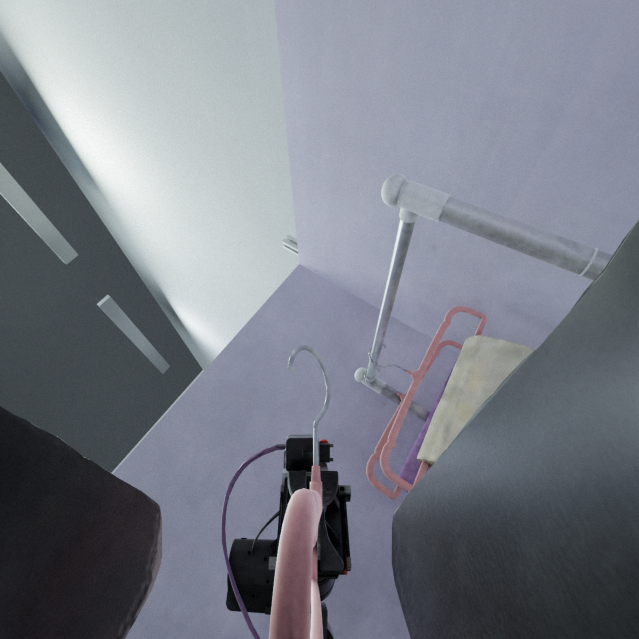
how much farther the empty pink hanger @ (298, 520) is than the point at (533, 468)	46 millimetres
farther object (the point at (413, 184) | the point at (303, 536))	The point at (413, 184)
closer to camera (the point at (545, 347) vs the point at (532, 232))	The point at (545, 347)
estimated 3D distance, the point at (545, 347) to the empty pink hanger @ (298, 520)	62 millimetres
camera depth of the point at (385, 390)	775 millimetres
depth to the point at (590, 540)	22 millimetres
